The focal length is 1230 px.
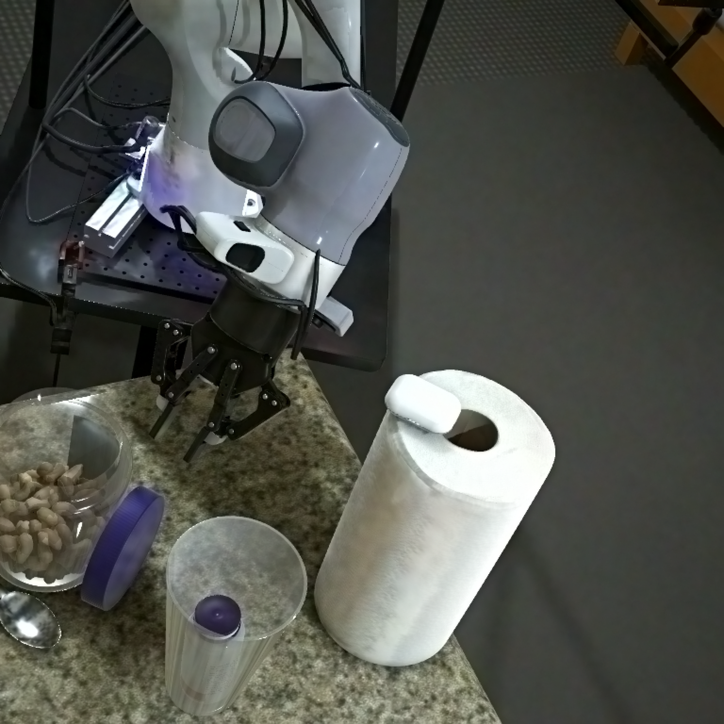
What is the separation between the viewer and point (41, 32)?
1.787m

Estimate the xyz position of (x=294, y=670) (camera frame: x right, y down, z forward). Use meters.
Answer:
(-0.062, 0.284, 1.134)

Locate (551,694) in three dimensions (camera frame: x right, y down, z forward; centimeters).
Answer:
(35.2, 61.9, 229.5)

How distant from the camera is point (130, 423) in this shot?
1.270m

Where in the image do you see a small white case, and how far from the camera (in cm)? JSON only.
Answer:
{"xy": [422, 410], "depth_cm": 97.9}

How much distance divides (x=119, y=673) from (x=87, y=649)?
0.037 metres

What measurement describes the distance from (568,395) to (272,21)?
1.538 metres

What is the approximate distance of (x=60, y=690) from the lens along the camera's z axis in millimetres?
1067

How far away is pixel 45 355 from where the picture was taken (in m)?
2.518

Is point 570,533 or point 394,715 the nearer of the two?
point 394,715

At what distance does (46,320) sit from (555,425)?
1128mm

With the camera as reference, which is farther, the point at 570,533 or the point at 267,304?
the point at 570,533

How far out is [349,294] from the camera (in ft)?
5.904

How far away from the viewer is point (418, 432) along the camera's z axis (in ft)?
3.233

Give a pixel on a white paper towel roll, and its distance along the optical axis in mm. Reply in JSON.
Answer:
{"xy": [396, 530], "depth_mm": 1011}

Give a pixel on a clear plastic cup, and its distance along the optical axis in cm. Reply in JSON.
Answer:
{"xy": [214, 683], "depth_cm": 101.1}

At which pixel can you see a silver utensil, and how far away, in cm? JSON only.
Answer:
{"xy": [32, 611], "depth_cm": 110.5}

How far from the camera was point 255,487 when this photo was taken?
125.7cm

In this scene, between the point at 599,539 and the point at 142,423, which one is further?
the point at 599,539

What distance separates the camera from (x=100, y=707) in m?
1.065

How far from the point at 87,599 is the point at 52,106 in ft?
3.395
